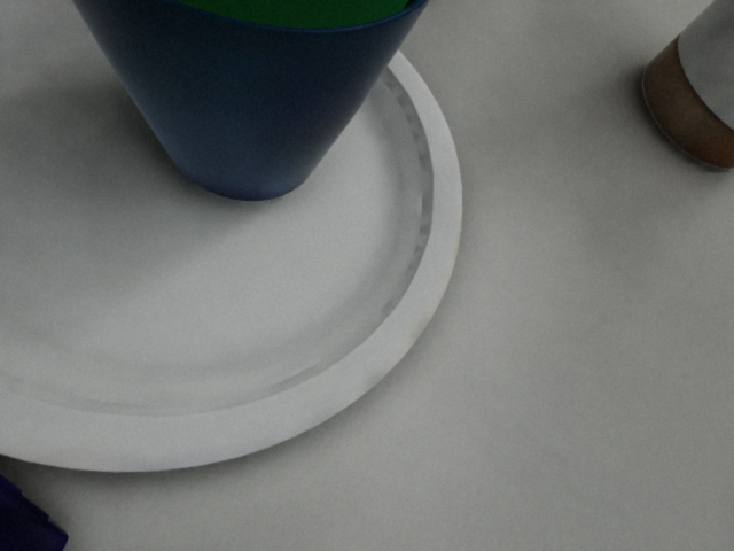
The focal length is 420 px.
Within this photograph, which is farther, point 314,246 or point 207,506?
point 314,246

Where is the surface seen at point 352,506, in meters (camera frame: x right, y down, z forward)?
(-0.004, 0.065, 0.119)

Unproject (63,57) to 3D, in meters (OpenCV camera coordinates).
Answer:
(-0.099, -0.071, 0.138)

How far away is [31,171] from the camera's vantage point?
0.123m

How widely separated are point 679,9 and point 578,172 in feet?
0.596

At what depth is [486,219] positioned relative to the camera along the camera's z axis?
0.168 meters

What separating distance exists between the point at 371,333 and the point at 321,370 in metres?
0.018

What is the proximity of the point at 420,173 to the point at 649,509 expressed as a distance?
0.140m

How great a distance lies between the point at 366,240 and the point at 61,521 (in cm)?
11.1

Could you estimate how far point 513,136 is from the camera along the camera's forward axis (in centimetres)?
18.9

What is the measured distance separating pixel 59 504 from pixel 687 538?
0.192 meters

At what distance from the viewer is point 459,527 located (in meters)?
0.125

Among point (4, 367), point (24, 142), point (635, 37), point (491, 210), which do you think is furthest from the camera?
point (635, 37)

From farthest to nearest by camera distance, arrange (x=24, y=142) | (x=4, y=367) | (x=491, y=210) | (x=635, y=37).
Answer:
(x=635, y=37) → (x=491, y=210) → (x=24, y=142) → (x=4, y=367)

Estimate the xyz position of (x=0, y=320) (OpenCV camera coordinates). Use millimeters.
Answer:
(-92, 11, 107)

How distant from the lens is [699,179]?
21.7cm

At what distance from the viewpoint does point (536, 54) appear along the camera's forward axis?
21.4 centimetres

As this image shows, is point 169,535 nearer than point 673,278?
Yes

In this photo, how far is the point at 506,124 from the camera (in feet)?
0.624

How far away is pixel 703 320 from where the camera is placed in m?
0.183

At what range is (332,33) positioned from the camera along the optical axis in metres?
0.068

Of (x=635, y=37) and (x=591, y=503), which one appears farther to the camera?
(x=635, y=37)

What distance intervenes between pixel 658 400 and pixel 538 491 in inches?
2.60
